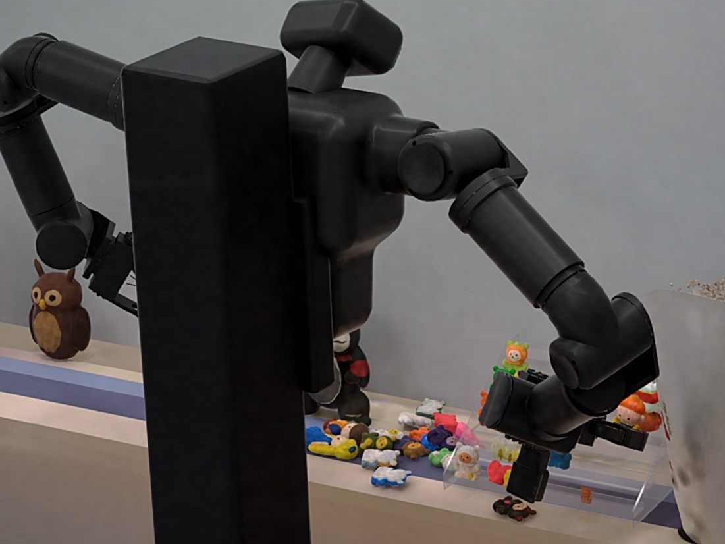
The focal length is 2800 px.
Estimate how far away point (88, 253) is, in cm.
418.1
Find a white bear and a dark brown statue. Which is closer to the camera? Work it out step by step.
White bear: pixel (467, 463), depth ≈ 410.7 cm
Dark brown statue: pixel (58, 307), depth ≈ 457.6 cm
Comparison: 410.7 < 457.6
Closer: white bear
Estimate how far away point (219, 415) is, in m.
3.555
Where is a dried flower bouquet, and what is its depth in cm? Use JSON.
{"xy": [714, 350], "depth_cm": 374.1}
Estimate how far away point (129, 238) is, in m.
4.096
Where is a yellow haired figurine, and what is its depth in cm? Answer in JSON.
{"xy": [329, 442], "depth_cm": 424.6}
